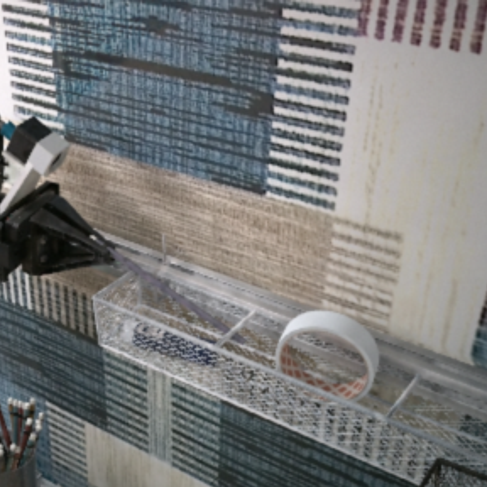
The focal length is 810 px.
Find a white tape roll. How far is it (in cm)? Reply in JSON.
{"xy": [300, 327], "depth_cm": 68.7}
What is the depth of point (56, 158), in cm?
75.3
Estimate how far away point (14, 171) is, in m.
0.768
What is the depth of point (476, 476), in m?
0.597
